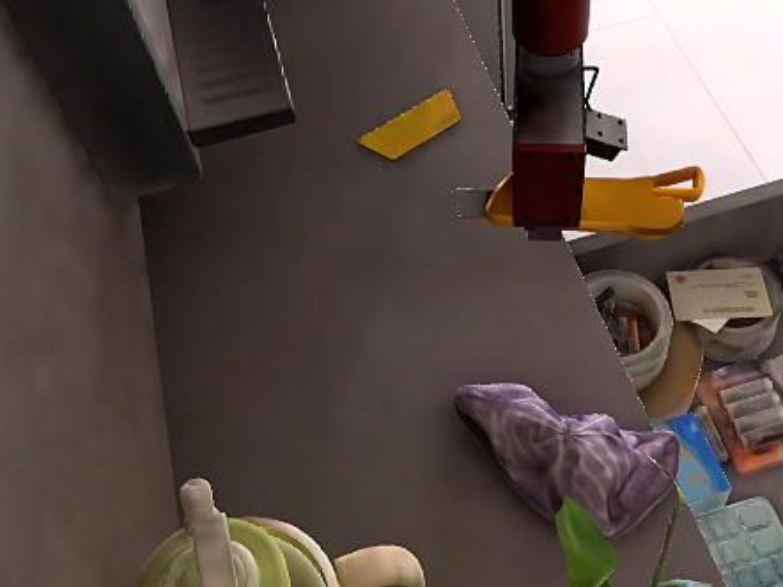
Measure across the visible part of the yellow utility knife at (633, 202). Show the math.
Actual size ~ 4.5 cm
Endpoints: (630, 177), (637, 237)
Size in the image = sqrt((637 - 630)**2 + (237 - 177)**2) = 60 px
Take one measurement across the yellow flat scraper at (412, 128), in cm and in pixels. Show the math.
Actual size ~ 9.1 cm
Endpoints: (373, 151), (455, 104)
Size in the image = sqrt((455 - 373)**2 + (151 - 104)**2) = 95 px
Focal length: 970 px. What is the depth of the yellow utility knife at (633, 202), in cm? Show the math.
Distance from the camera = focal length * actual size / size in the image = 970 * 4.5 / 60 = 72.8 cm
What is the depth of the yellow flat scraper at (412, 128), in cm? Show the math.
Distance from the camera = focal length * actual size / size in the image = 970 * 9.1 / 95 = 92.9 cm
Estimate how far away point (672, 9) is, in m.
2.45
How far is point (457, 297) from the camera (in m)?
0.79
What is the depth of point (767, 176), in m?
2.10
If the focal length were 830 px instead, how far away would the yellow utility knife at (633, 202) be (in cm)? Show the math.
Distance from the camera = focal length * actual size / size in the image = 830 * 4.5 / 60 = 62.2 cm
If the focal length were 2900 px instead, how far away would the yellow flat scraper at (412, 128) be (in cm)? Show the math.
Distance from the camera = focal length * actual size / size in the image = 2900 * 9.1 / 95 = 277.8 cm
